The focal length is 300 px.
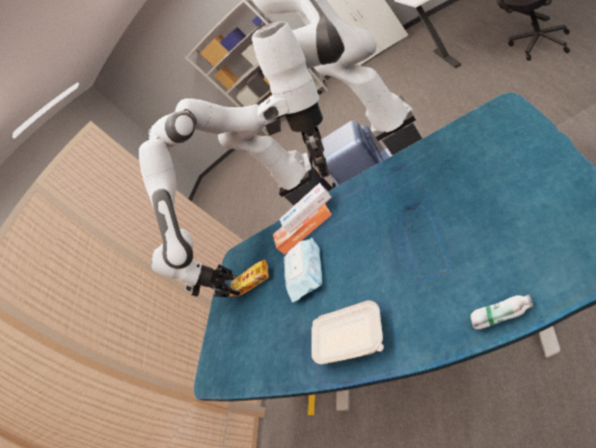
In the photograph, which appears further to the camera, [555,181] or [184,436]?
[184,436]

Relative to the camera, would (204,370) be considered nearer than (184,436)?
Yes

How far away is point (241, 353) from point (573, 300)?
36.30 inches

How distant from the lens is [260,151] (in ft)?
3.823

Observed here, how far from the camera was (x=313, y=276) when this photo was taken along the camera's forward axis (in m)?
0.825

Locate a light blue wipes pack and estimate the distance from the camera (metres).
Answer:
(303,266), 0.841 metres

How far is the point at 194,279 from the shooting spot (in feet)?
3.207

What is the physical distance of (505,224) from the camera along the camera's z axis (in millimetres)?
554

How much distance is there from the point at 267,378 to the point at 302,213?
0.544 m

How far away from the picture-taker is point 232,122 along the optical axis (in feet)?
3.387

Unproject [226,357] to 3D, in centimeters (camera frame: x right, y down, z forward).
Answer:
(-25.0, 46.6, 93.6)

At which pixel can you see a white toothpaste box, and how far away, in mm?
[315, 202], 990 mm

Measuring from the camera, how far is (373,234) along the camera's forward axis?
82.9 centimetres

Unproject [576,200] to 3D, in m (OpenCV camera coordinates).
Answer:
(0.610, -0.050, 0.441)

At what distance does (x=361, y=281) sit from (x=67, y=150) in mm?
1475

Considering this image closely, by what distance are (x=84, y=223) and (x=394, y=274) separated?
1315mm

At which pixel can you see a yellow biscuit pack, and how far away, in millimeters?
(252, 273), 1031 millimeters

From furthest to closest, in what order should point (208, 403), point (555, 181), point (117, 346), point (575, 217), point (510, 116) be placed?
point (208, 403)
point (117, 346)
point (510, 116)
point (555, 181)
point (575, 217)

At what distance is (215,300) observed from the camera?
1.201 meters

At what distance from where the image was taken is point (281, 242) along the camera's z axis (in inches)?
40.97

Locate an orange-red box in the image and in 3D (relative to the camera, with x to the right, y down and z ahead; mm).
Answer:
(284, 240), at (-49, 59, 1036)
